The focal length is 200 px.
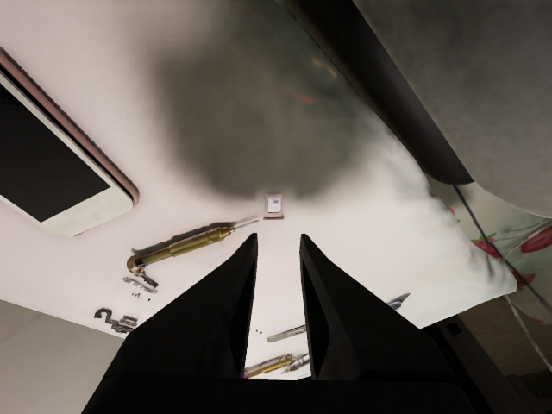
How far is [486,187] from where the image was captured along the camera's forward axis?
0.129 metres

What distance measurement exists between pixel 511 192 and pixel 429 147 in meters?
0.064

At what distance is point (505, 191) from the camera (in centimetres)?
11.5

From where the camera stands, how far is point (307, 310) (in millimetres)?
95

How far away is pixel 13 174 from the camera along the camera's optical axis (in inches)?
4.80

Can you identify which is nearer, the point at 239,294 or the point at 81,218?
the point at 239,294

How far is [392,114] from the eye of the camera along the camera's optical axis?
155 mm

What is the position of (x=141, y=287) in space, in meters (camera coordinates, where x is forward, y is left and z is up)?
(0.197, 0.130, -0.078)

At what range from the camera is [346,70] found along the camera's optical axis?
152 millimetres

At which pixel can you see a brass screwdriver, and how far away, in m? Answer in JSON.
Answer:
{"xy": [183, 247], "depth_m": 0.154}

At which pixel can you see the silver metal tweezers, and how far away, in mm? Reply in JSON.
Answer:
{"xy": [283, 335], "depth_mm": 243}

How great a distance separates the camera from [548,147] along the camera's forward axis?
0.082 meters

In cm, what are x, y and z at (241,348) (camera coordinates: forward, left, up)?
(8.6, 1.5, -6.0)

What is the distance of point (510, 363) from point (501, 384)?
0.919 metres

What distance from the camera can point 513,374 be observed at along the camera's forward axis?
0.914 m

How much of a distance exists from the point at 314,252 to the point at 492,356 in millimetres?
1276

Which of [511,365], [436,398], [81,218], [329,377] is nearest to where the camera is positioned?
[436,398]

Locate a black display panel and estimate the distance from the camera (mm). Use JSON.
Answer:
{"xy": [73, 197], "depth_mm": 131}

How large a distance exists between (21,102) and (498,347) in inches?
52.29

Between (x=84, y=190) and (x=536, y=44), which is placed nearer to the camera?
(x=536, y=44)
